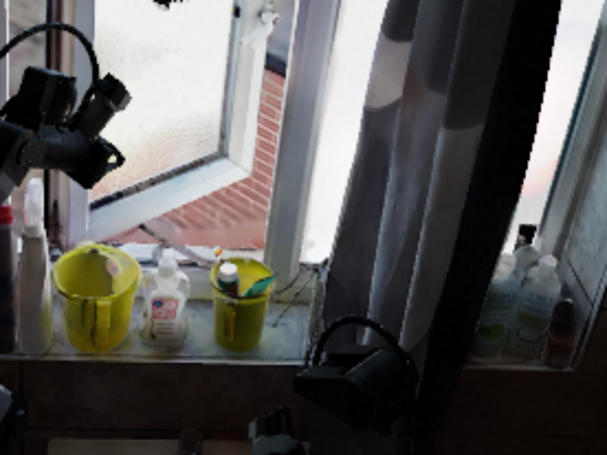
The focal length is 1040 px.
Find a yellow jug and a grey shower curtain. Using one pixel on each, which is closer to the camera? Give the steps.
Yellow jug: pixel (100, 315), depth ~ 165.2 cm
Grey shower curtain: pixel (427, 256), depth ~ 138.9 cm
Comparison: 138.9 < 165.2
Answer: grey shower curtain
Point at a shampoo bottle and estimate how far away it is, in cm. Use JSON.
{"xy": [520, 341], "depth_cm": 181.4}
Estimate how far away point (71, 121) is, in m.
1.38
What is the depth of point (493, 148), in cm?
135.0
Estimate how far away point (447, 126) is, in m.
1.29
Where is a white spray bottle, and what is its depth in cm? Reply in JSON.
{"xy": [36, 282], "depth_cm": 163.8}
